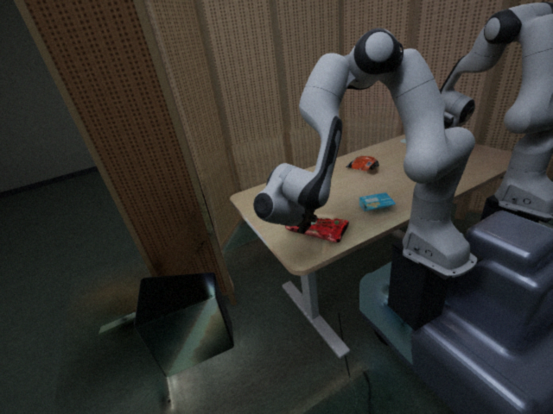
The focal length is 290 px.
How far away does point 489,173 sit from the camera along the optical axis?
132.7 centimetres

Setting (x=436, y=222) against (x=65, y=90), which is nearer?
(x=436, y=222)

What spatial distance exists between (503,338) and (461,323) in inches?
5.09

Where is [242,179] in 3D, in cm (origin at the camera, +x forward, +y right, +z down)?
(239.0, -28.6, -22.8)

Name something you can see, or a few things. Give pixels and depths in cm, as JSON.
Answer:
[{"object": "blue food package", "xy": [372, 202], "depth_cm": 118.4}, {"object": "orange snack bag", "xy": [356, 163], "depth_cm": 153.2}, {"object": "red snack bag", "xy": [328, 228], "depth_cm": 107.8}]

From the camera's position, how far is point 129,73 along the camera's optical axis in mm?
1129

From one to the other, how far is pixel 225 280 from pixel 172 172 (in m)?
0.73

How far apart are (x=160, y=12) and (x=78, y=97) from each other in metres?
0.69

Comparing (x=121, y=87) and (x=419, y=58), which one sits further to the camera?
(x=121, y=87)

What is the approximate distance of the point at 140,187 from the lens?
139.2 centimetres

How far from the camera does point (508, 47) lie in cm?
162.6

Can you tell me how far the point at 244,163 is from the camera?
7.654 ft

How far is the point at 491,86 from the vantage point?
68.68 inches

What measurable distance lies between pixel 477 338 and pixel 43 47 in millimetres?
1942

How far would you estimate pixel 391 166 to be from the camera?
5.033 feet

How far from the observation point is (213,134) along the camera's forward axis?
2040 millimetres

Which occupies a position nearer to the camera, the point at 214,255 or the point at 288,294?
the point at 214,255

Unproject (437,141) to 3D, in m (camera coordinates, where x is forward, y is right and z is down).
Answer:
(0.731, 0.413, -0.169)
